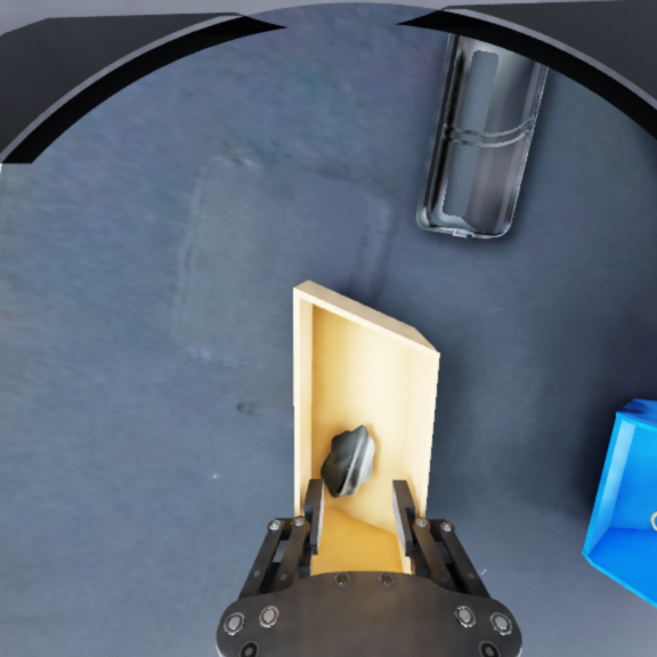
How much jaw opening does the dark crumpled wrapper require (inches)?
It's about 1.1 inches across.
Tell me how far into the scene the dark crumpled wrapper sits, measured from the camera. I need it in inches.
Roughly 7.4 inches from the viewpoint.
